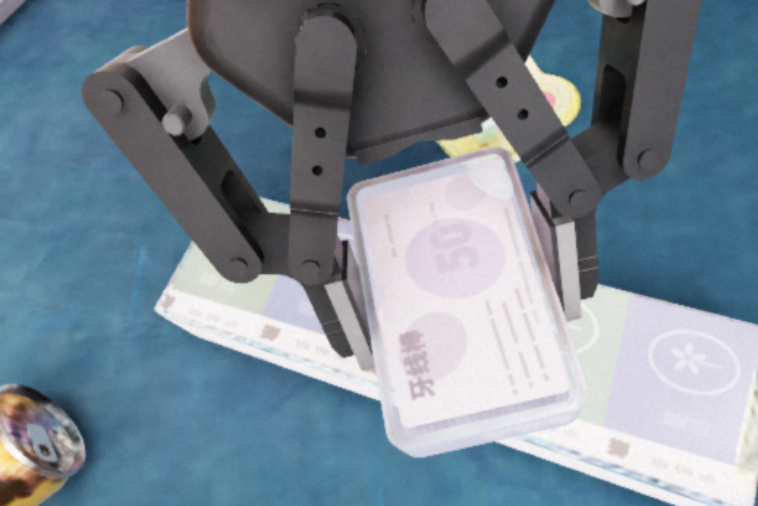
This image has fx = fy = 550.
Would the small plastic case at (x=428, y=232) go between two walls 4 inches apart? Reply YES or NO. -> YES
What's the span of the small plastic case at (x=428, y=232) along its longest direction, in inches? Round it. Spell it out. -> Four inches
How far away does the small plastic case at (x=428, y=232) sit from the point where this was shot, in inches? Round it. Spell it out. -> Seven inches
